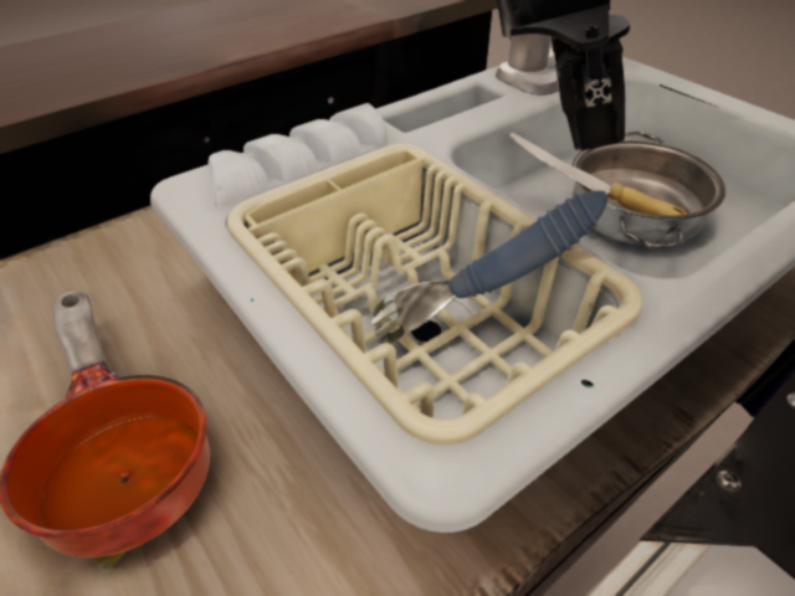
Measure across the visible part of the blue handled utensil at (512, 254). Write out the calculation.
True span ≈ 12.6 cm
Edge pixels: (382, 325), (605, 204)
Apparent span = √((605 - 382)² + (325 - 204)²) = 254 px
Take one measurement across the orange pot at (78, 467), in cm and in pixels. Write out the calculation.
True span ≈ 9.1 cm
Edge pixels: (41, 414), (208, 466)
Apparent span = √((208 - 41)² + (466 - 414)²) = 175 px
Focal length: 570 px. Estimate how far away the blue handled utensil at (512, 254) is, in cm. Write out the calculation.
Depth = focal length × true span / apparent span = 570 × 12.6 / 254 = 28.3 cm
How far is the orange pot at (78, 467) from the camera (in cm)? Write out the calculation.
Depth = focal length × true span / apparent span = 570 × 9.1 / 175 = 29.6 cm
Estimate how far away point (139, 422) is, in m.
0.317
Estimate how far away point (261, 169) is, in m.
0.331
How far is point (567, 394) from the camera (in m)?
0.229
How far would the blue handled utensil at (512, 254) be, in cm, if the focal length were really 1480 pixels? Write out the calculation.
Depth = focal length × true span / apparent span = 1480 × 12.6 / 254 = 73.4 cm
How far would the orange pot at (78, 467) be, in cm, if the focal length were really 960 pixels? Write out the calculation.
Depth = focal length × true span / apparent span = 960 × 9.1 / 175 = 49.9 cm
